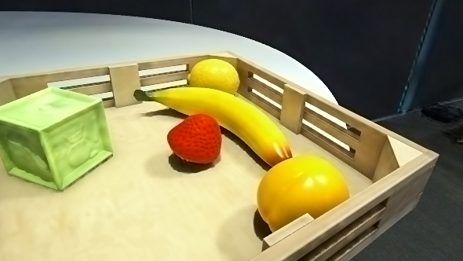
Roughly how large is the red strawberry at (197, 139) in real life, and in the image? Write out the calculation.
True size ~ 4.3 cm
Edges: (168, 144), (221, 135)
Size in the image = sqrt((221 - 168)**2 + (144 - 135)**2) = 54 px
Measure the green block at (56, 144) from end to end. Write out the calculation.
True size ~ 8.0 cm
Edges: (36, 92), (71, 183)
Size in the image = sqrt((71 - 36)**2 + (183 - 92)**2) = 97 px
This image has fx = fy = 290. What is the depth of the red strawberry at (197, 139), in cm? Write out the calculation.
Distance from the camera = focal length * true size / size in the image = 290 * 4.3 / 54 = 23.1 cm
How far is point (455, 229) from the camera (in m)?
1.230
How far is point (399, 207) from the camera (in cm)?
21.6
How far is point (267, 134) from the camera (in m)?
0.264
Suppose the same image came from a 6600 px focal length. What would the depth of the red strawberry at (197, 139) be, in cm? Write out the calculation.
Distance from the camera = focal length * true size / size in the image = 6600 * 4.3 / 54 = 525.6 cm
